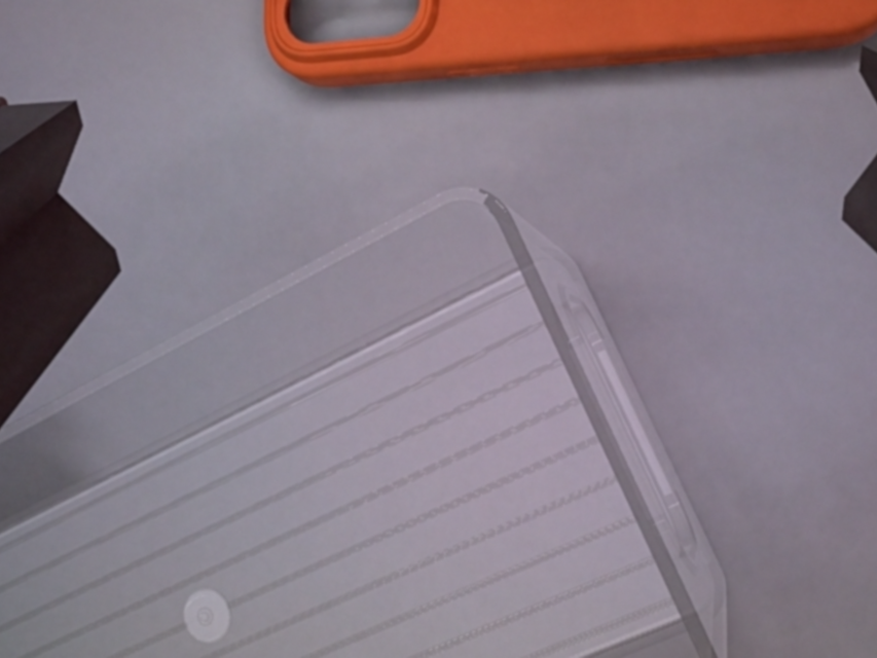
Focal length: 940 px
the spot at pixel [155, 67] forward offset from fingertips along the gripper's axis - 156 mm
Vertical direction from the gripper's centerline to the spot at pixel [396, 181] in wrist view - down
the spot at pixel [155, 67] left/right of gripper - left
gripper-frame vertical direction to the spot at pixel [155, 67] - down
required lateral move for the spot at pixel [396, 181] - left
